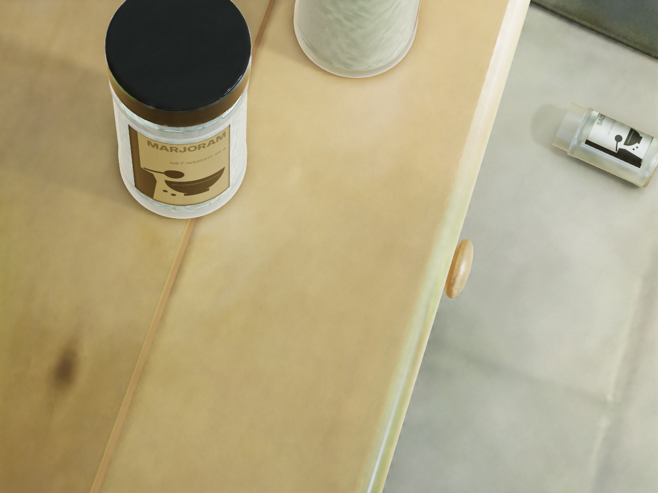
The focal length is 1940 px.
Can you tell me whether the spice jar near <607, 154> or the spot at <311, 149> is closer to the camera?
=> The spot at <311, 149>
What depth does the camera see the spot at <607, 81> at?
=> 1688 millimeters
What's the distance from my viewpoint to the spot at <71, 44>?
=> 687 millimeters
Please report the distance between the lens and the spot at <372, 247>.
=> 664 millimeters
